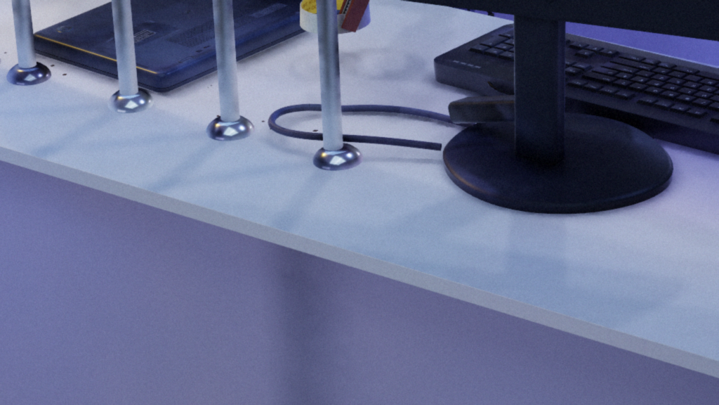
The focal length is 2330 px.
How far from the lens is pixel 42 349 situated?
272.4 centimetres

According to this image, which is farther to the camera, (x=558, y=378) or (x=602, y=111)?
(x=602, y=111)

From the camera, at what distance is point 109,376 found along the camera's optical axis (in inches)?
105.03

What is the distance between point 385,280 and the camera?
7.704 ft

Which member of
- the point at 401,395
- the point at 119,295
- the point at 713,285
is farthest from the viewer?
the point at 119,295

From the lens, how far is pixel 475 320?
2.295 metres

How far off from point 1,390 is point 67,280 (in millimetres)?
226

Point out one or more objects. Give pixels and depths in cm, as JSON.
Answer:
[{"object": "metal bars", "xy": [344, 152], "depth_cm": 246.7}, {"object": "dark cable", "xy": [359, 107], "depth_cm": 259.1}]

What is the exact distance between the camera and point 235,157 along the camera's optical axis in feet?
8.201

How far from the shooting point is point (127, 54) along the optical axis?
8.551 feet

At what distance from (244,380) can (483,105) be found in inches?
15.68

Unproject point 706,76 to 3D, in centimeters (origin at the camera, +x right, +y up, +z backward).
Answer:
(38.6, 14.1, -259.8)

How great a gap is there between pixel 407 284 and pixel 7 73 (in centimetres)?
66.0

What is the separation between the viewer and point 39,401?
2764 millimetres

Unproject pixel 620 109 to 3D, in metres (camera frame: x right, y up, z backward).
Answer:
(0.282, 0.101, -2.517)

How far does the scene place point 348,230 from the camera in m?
2.332

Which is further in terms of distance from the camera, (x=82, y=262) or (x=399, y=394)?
(x=82, y=262)

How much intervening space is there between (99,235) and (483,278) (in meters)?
0.544
